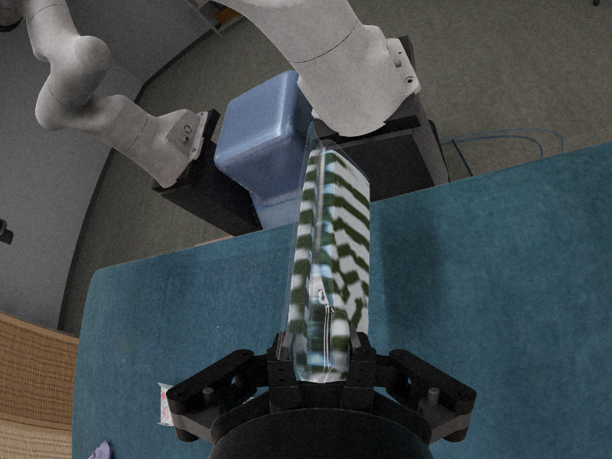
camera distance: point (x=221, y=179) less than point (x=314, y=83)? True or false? False.
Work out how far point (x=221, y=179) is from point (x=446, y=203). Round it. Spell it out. Fifty-eight centimetres.
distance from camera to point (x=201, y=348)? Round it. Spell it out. Forty-eight centimetres.
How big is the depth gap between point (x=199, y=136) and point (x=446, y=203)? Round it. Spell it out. Thirty-six centimetres.
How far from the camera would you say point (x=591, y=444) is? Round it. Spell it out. Sixteen centimetres.
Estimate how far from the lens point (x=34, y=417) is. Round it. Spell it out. Eighty-four centimetres.
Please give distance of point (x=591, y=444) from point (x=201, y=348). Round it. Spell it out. Fifty-four centimetres.
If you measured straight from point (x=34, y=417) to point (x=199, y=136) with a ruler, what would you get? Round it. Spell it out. One hundred thirty-nine centimetres.
